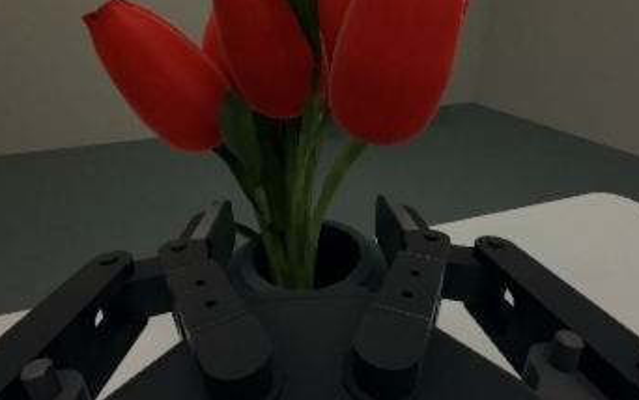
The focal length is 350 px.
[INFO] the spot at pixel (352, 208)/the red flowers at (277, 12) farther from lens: the spot at pixel (352, 208)
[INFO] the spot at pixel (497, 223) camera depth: 0.545 metres
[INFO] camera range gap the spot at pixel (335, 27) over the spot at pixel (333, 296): 0.038 metres
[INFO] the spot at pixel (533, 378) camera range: 0.074 metres
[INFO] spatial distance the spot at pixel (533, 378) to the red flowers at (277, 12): 0.110 metres
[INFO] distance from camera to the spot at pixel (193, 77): 0.112 metres
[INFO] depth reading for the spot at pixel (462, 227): 0.540 metres
